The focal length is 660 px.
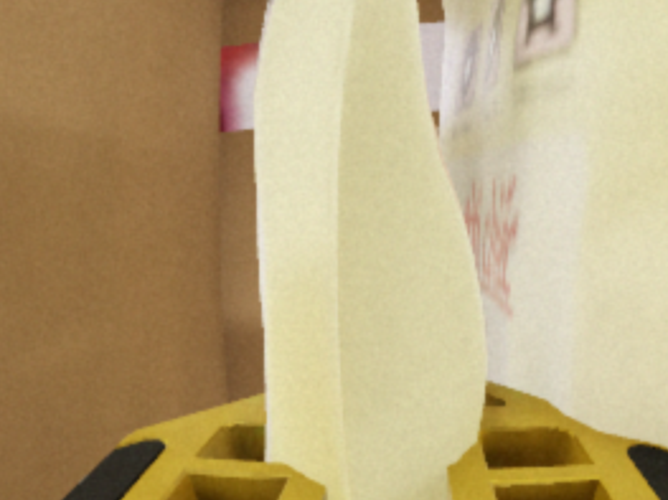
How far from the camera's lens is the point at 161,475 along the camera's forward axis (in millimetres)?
63

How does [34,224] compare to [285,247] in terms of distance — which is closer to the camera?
[285,247]

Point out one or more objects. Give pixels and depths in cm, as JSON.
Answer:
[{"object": "yellow plastic bag", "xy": [400, 313], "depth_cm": 5.8}]

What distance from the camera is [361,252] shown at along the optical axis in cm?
5.4

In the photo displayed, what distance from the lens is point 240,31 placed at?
0.226 meters

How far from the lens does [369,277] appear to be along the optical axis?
56 millimetres

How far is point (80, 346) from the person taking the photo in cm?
14.1

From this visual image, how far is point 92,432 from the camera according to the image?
143 mm

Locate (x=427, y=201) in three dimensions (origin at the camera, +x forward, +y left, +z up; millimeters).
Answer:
(60, -9, 4)

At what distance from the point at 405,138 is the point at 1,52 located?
9.4 centimetres

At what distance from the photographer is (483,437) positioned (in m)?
0.072

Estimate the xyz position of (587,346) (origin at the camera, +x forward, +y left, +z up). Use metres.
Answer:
(0.070, -0.028, -0.011)

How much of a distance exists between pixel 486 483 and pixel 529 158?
46 mm

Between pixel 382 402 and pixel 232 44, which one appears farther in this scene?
pixel 232 44

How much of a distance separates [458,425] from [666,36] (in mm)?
46

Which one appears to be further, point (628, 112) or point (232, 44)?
point (232, 44)

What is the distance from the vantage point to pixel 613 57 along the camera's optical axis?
0.067m
